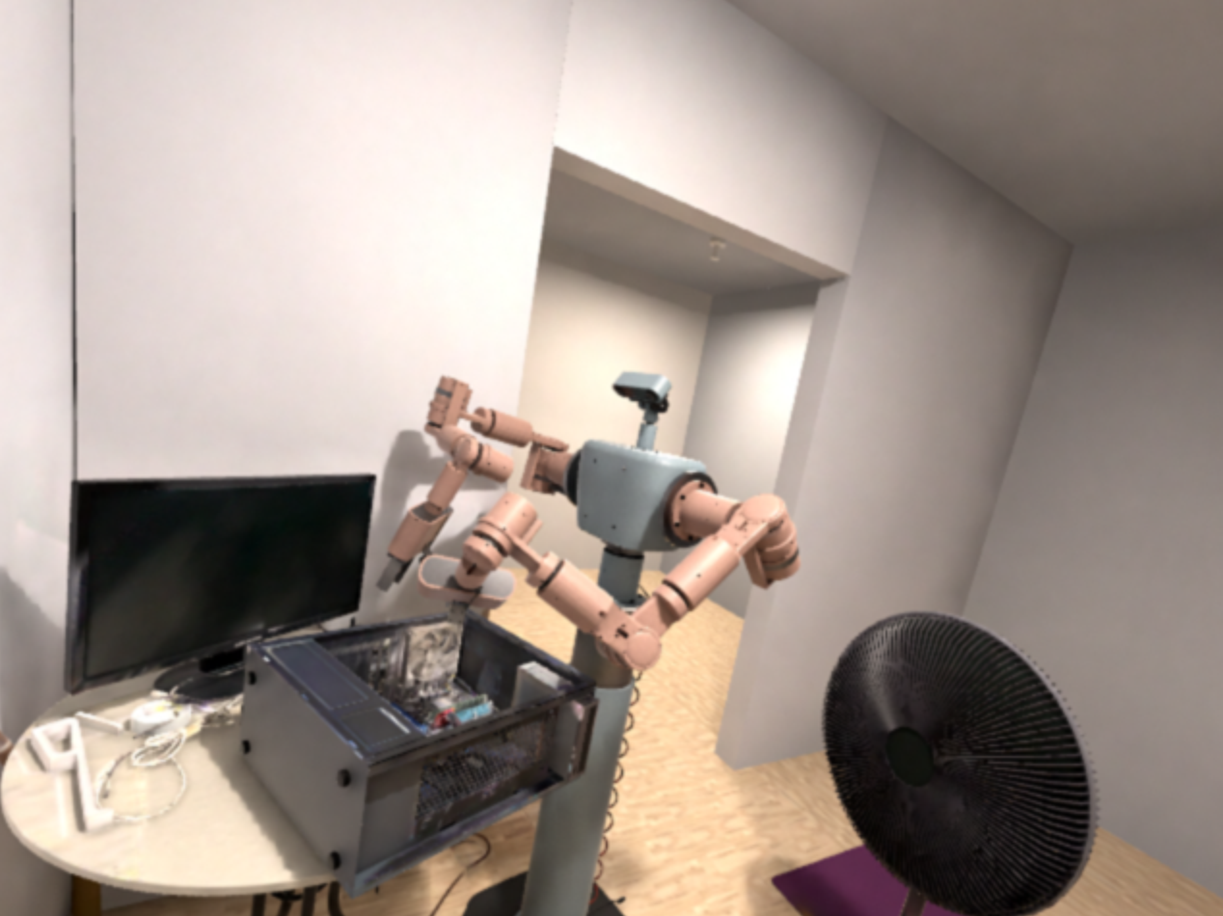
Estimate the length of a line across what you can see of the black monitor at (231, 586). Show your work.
True size ≈ 56.1 cm
Edges: (67, 586), (362, 586)
Apparent size = 362 - 67 = 295 px
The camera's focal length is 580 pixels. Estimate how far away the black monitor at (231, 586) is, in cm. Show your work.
Depth = focal length · true size / apparent size = 580 · 56.1 / 295 = 110.3 cm
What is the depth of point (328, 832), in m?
0.770
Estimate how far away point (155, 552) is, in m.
0.959
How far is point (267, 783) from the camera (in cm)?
89.5
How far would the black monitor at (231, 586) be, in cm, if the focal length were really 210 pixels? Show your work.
Depth = focal length · true size / apparent size = 210 · 56.1 / 295 = 39.9 cm
